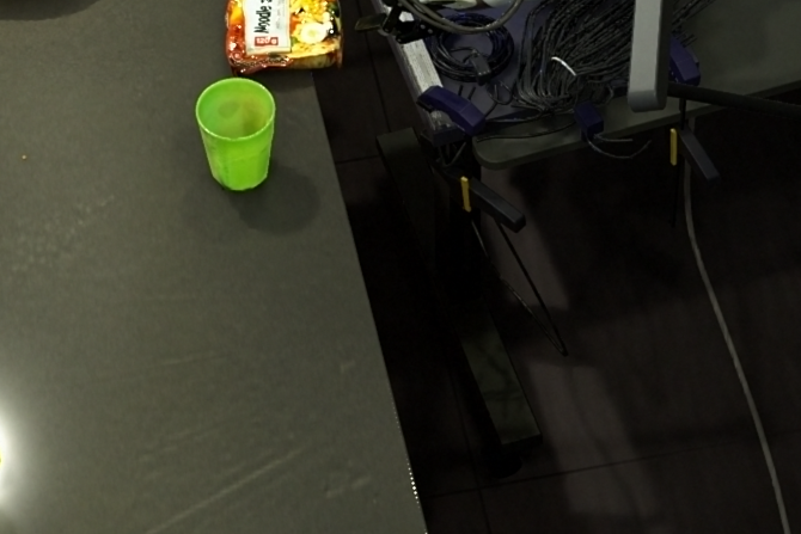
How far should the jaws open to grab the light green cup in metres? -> 0.08
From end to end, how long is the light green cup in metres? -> 0.13
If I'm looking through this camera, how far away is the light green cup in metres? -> 3.20
